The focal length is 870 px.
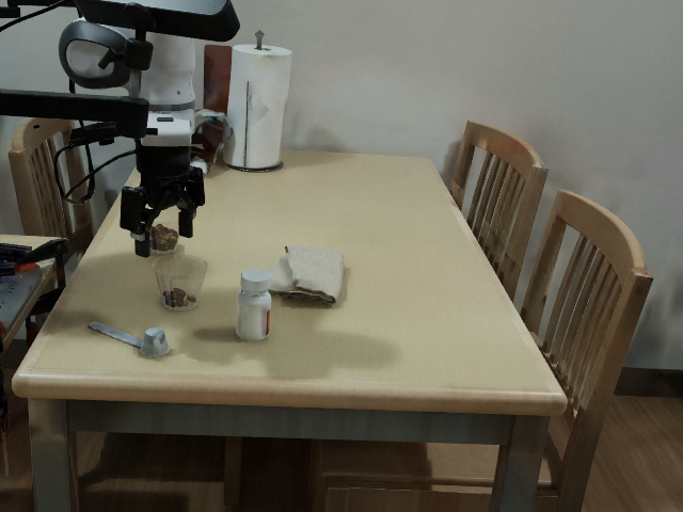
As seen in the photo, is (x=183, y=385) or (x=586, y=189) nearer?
(x=183, y=385)

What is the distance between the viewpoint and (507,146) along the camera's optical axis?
223.0cm

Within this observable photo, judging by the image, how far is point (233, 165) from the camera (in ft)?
7.01

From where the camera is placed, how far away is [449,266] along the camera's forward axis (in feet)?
5.41

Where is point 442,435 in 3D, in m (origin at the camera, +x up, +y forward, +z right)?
(-0.262, 1.270, 0.147)

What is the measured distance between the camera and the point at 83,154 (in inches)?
96.31

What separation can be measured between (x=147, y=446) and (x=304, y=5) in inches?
49.48

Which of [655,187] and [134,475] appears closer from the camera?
[134,475]

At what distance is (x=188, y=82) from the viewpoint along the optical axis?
1.15 meters

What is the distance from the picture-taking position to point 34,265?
1.55 m

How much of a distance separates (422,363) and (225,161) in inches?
40.87

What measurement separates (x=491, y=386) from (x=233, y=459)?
1033mm

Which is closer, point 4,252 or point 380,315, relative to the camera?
point 380,315

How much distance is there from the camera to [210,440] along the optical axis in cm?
240.4

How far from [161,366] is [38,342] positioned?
189mm

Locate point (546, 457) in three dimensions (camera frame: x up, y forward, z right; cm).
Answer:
(-38.4, 166.5, 39.3)

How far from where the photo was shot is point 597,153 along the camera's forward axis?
2.52 m
